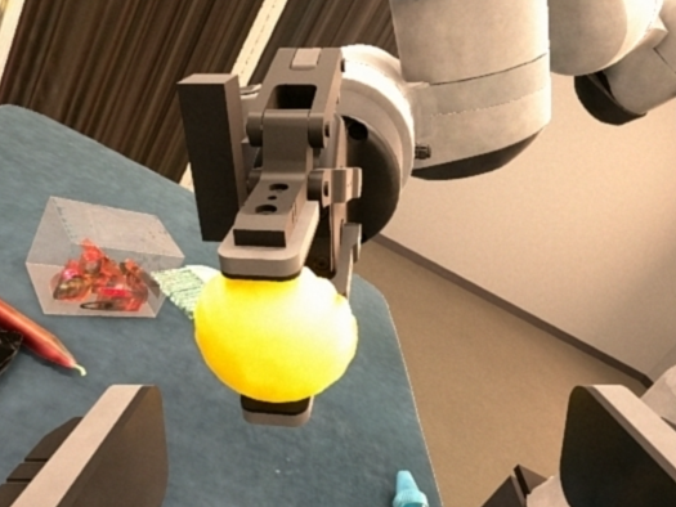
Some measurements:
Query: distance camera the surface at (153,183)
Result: 839 millimetres
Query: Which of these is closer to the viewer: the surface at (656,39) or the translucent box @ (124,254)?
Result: the translucent box @ (124,254)
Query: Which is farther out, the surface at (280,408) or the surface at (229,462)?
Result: the surface at (229,462)
